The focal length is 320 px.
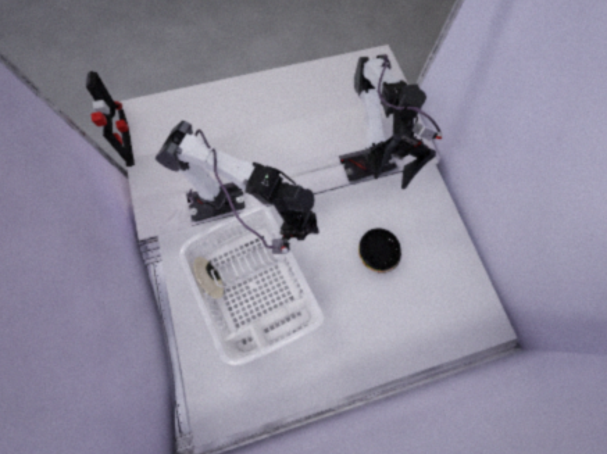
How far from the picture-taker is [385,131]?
1.320 m

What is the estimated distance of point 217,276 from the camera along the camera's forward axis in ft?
3.610

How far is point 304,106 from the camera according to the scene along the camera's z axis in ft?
4.417

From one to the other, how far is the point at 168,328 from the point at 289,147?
2.626 ft

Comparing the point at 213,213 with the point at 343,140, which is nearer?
the point at 213,213

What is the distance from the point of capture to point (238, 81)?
1375mm

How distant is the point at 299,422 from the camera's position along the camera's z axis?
0.995 m

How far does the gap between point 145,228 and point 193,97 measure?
0.582m

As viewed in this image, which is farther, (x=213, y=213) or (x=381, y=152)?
(x=213, y=213)

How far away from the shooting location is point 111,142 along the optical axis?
113.0 centimetres

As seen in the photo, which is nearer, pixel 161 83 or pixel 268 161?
pixel 268 161

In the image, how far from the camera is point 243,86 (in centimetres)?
136.7

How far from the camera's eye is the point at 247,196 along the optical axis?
3.999 feet

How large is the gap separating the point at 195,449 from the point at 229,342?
338mm

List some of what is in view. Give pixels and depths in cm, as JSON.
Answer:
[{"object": "white dish rack", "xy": [236, 350], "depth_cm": 101.0}, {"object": "black plate", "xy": [385, 249], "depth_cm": 113.0}, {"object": "beige plate", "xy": [199, 263], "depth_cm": 104.6}]

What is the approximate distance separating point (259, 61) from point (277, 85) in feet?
3.954

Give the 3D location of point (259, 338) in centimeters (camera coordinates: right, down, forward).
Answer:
(-13.6, 34.1, 97.0)

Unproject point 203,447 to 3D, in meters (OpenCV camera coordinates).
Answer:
(-0.308, 0.681, 0.967)
